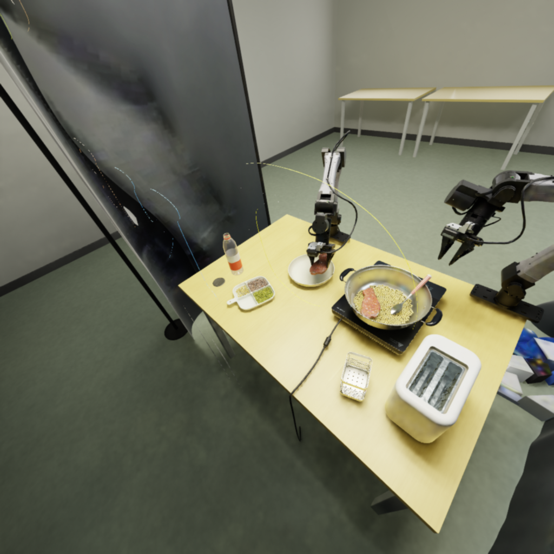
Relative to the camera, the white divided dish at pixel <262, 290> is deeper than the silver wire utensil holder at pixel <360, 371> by 303 mm.
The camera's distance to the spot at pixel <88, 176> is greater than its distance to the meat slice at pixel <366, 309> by 211 mm.
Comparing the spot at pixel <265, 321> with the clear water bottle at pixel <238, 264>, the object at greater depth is the clear water bottle at pixel <238, 264>.
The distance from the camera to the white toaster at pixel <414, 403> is 559 mm.
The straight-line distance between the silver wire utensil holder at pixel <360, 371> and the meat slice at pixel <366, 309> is 210 mm.
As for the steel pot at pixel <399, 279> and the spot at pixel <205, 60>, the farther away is the spot at pixel <205, 60>.
